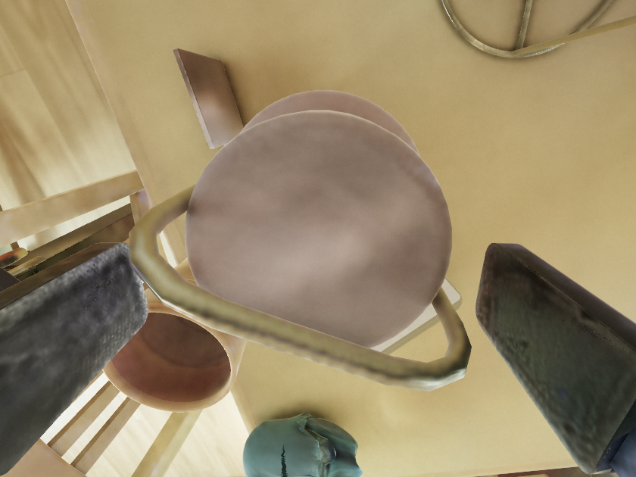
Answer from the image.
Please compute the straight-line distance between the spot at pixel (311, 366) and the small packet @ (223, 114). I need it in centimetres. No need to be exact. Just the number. 33
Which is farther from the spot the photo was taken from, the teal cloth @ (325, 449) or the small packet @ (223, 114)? teal cloth
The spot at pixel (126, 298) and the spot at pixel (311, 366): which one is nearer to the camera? spot at pixel (126, 298)
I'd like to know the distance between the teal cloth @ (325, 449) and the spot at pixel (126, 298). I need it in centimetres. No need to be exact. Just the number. 39
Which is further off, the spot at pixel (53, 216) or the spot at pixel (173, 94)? spot at pixel (53, 216)
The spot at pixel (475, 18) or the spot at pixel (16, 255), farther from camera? spot at pixel (16, 255)
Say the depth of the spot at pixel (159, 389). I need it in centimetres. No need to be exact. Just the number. 27
